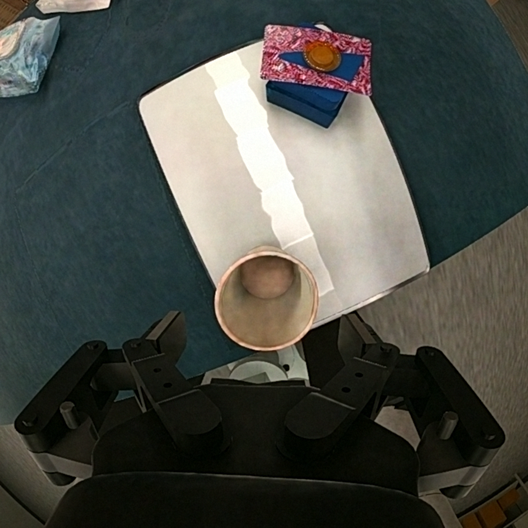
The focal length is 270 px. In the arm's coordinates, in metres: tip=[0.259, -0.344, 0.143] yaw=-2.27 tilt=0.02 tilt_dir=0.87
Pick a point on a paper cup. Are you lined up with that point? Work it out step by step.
Paper cup: pixel (276, 313)
Going straight down, the gripper lands at: (267, 275)
Offset right in the picture ≈ 0.008 m
Offset up in the picture ≈ -0.027 m
Picture right, in the arm's axes = (cos(yaw), sin(yaw)) = (cos(-2.27), sin(-2.27)) = (-0.644, -0.765)
Picture up, in the arm's axes = (-sin(yaw), cos(yaw)) = (0.765, -0.644)
Move = offset right · picture right + offset up · picture up = 0.008 · (-0.644, -0.765) + (-0.027) · (0.765, -0.644) = (-0.026, 0.011) m
Target = tip + move = (0.259, -0.344) + (-0.026, 0.011) = (0.233, -0.333) m
Distance to move = √((-0.026)² + 0.011²) = 0.028 m
Lined up (within 0.02 m)? 0.028 ≥ 0.02, so no
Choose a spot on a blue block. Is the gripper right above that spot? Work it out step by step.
Blue block: pixel (329, 102)
Going straight down, the gripper lands at: (267, 275)
Offset right in the picture ≈ 0.049 m
Offset up in the picture ≈ 0.150 m
Picture right, in the arm's axes = (cos(yaw), sin(yaw)) = (cos(-2.27), sin(-2.27)) = (-0.644, -0.765)
Picture up, in the arm's axes = (-sin(yaw), cos(yaw)) = (0.765, -0.644)
Move = offset right · picture right + offset up · picture up = 0.049 · (-0.644, -0.765) + 0.150 · (0.765, -0.644) = (0.083, -0.134) m
Target = tip + move = (0.259, -0.344) + (0.083, -0.134) = (0.342, -0.478) m
Distance to move = √(0.083² + (-0.134)²) = 0.158 m
Lined up (within 0.02 m)? 0.158 ≥ 0.02, so no
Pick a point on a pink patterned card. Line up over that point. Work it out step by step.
Pink patterned card: pixel (278, 34)
Going straight down, the gripper lands at: (267, 275)
Offset right in the picture ≈ 0.009 m
Offset up in the picture ≈ 0.210 m
Picture right, in the arm's axes = (cos(yaw), sin(yaw)) = (cos(-2.27), sin(-2.27)) = (-0.644, -0.765)
Picture up, in the arm's axes = (-sin(yaw), cos(yaw)) = (0.765, -0.644)
Move = offset right · picture right + offset up · picture up = 0.009 · (-0.644, -0.765) + 0.210 · (0.765, -0.644) = (0.155, -0.142) m
Target = tip + move = (0.259, -0.344) + (0.155, -0.142) = (0.414, -0.486) m
Distance to move = √(0.155² + (-0.142)²) = 0.210 m
Lined up to begin with (within 0.02 m)? 0.210 ≥ 0.02, so no
